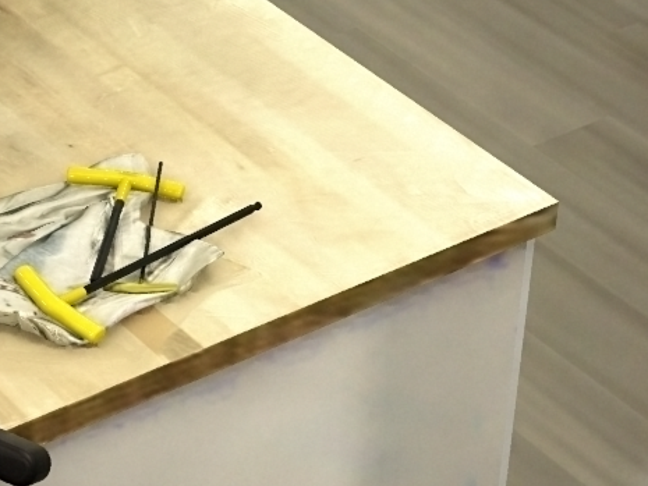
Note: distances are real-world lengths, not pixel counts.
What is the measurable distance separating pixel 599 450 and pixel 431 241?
1208mm

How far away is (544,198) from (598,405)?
3.896 feet

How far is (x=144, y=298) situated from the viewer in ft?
9.219

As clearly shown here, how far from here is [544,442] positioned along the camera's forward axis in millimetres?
4091

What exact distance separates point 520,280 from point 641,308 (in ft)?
4.352

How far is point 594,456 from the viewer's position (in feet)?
13.353

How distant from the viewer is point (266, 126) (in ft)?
10.281

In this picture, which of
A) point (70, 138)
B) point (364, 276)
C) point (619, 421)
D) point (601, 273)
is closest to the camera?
point (364, 276)

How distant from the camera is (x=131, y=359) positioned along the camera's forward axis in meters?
2.750

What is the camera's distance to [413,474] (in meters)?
3.152

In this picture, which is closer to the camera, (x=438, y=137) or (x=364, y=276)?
(x=364, y=276)

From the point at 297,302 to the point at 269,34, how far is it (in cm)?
56.3

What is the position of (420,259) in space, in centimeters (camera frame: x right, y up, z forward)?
(10.4, -1.8, 292.7)

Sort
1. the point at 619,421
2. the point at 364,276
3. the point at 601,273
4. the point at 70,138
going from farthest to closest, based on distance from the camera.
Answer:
the point at 601,273 → the point at 619,421 → the point at 70,138 → the point at 364,276

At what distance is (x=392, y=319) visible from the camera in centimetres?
298.6

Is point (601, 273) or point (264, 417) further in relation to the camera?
point (601, 273)

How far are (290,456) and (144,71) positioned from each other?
527 mm

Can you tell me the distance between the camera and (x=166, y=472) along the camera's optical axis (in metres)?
2.868

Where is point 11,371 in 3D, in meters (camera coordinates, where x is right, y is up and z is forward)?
(-0.315, -0.129, 2.724)

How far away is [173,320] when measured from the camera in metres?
2.809

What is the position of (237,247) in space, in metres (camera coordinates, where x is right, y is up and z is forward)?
(-0.094, -0.005, 2.926)

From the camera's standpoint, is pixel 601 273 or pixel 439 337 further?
pixel 601 273

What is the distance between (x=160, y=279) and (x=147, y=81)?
41.6 cm
